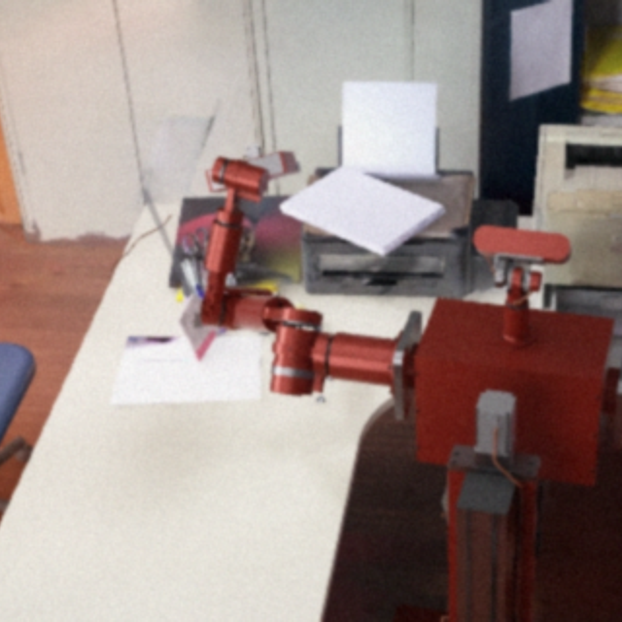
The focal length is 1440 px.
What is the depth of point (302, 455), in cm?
280.2
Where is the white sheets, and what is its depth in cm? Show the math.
Position in the image: (144, 360)
Edges: (118, 371), (260, 371)
Size in the image = 260 - 118 = 142 px
True size ≈ 29.9 cm
Depth = focal length * true size / size in the image = 1440 * 29.9 / 142 = 303.2 cm
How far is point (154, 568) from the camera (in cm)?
256.2
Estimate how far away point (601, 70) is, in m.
4.305
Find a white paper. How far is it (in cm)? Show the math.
Position in the image: (393, 119)
Edges: (342, 126), (434, 128)
Size in the image = sqrt((434 - 342)^2 + (128 - 126)^2) = 92 px
True size ≈ 21.8 cm
Depth = focal length * true size / size in the image = 1440 * 21.8 / 92 = 341.2 cm
